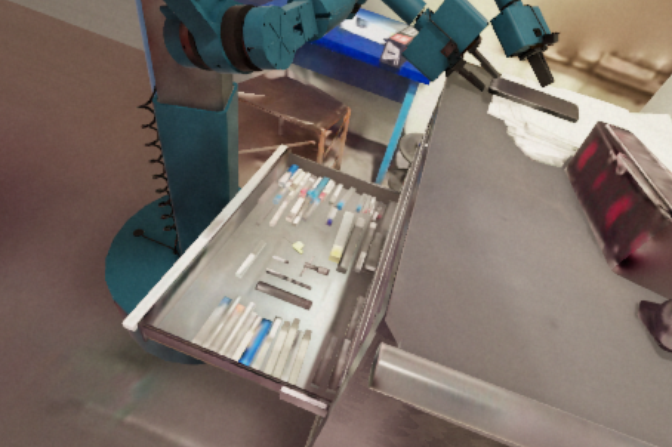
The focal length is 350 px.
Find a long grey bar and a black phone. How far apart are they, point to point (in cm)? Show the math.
Long grey bar: at (406, 376), depth ≈ 23.2 cm
Black phone: at (509, 92), depth ≈ 64.4 cm
Gap across the image ≈ 37.1 cm
Depth gap = 64.4 - 23.2 = 41.2 cm
Total distance = √(gap across the image² + depth gap²) = √(37.1² + 41.2²) = 55.4 cm
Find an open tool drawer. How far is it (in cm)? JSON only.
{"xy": [231, 237], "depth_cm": 82.9}
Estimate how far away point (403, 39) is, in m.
1.323
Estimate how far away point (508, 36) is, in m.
0.686
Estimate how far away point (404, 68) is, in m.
1.369
